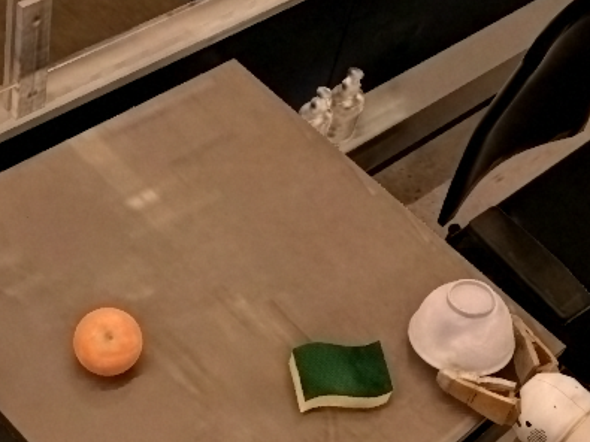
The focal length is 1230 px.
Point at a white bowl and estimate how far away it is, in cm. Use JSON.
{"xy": [457, 341], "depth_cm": 141.2}
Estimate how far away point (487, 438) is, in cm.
158.3
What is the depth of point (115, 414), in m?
1.34
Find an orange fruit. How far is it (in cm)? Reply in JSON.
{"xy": [96, 347], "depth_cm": 131.9}
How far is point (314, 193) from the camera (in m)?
1.62
